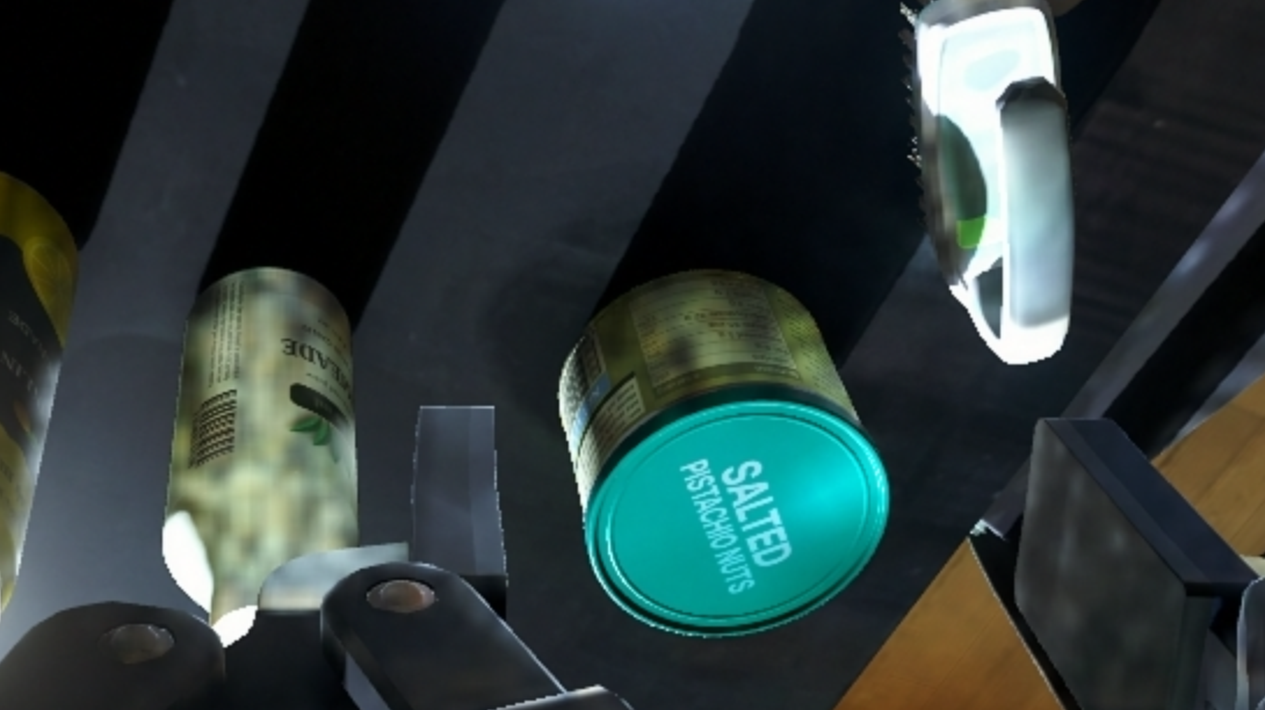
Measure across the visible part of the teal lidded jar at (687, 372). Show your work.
Physical span ≈ 8.1 cm
Opposite edges: (562, 415), (819, 327)
Span in pixels = √((819 − 562)² + (415 − 327)²) = 272 px
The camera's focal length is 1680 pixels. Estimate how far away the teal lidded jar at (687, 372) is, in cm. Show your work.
Depth = focal length × physical span / span in pixels = 1680 × 8.1 / 272 = 50.0 cm
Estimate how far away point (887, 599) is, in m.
0.589
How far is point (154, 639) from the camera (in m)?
0.114
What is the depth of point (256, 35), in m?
0.442
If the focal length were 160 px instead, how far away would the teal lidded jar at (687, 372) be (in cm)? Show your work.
Depth = focal length × physical span / span in pixels = 160 × 8.1 / 272 = 4.8 cm
